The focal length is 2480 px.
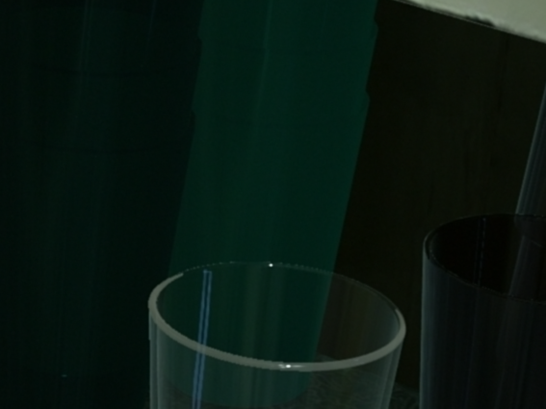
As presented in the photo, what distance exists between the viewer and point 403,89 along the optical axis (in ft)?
3.531

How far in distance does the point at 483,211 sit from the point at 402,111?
0.057m

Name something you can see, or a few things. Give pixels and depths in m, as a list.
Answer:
- clear glass (247,340): 0.879 m

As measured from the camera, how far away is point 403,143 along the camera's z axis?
3.555 ft

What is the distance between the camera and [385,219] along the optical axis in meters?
1.100

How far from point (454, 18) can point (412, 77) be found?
0.035m

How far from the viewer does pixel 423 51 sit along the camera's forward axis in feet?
3.495

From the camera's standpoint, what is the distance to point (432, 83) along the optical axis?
106.7cm

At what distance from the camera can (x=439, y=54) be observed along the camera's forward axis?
3.481 ft

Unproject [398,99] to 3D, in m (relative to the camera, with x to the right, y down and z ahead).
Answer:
(0.054, -0.046, 1.079)

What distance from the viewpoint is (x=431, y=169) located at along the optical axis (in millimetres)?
1079

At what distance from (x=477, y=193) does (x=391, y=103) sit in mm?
55

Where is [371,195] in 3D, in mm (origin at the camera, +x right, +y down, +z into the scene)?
(44, -4, 1101)

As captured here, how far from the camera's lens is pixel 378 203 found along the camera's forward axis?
3.608ft
